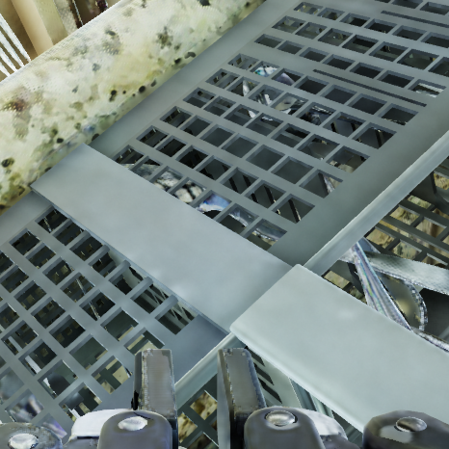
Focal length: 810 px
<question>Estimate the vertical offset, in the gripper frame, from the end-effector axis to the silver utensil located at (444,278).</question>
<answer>down 1.8 centimeters</answer>
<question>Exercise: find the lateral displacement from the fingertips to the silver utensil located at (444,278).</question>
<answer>right 11.0 centimeters</answer>
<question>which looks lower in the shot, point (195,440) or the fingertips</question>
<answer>point (195,440)</answer>
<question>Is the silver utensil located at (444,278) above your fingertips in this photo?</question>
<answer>yes</answer>
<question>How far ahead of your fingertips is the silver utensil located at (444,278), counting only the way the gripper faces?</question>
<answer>15.1 centimeters</answer>
